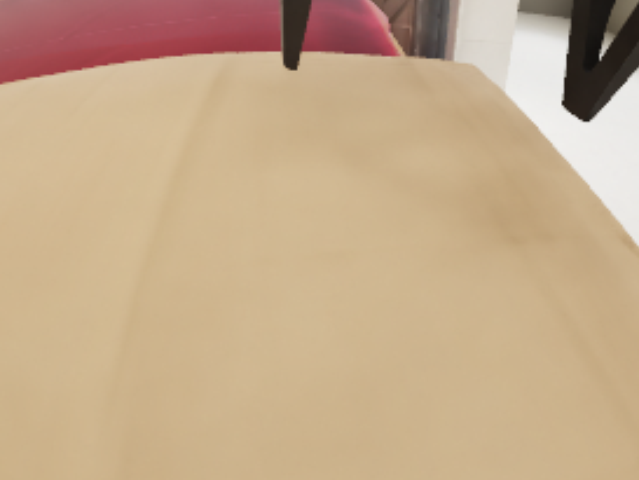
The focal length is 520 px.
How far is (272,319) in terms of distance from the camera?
0.304 ft

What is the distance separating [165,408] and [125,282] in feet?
0.110

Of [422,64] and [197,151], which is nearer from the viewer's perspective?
[197,151]

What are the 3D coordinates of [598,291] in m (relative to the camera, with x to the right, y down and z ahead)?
(0.058, 0.011, 0.096)

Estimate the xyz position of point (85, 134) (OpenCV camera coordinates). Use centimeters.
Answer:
(-7.8, -3.5, 15.8)

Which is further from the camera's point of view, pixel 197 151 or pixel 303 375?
pixel 197 151

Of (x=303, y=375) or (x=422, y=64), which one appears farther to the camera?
(x=422, y=64)

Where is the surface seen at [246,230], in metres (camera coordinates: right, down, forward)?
(-0.016, -0.002, 0.114)

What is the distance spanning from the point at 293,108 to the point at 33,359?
0.377ft

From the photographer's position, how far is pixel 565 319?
0.297 feet

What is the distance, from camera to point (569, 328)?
8.8cm

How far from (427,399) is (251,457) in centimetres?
2.9

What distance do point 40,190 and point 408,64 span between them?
154 mm

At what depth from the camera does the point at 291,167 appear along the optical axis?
0.447 feet

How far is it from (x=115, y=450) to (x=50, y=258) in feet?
0.179

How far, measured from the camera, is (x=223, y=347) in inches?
3.44

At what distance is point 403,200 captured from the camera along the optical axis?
0.123 metres

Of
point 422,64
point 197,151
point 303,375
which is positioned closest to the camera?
point 303,375

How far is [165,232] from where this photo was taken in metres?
0.114

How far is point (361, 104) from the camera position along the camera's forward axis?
0.171 m

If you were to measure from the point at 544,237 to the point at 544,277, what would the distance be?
1.5 centimetres

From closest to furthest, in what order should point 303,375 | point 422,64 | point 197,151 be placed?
point 303,375, point 197,151, point 422,64

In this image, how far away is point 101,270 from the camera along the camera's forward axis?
4.08 inches
